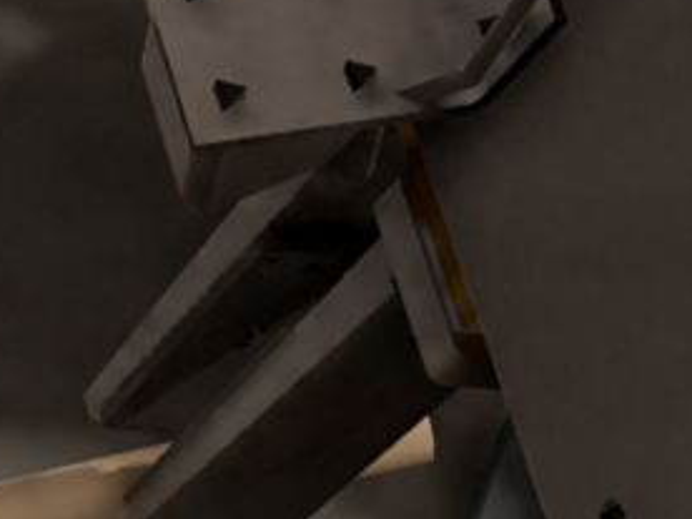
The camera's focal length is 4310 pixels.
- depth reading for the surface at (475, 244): 509 mm
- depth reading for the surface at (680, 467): 476 mm
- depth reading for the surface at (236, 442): 563 mm
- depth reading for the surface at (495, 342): 504 mm
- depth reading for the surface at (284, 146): 512 mm
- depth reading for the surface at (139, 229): 723 mm
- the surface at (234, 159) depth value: 508 mm
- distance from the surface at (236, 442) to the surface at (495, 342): 68 mm
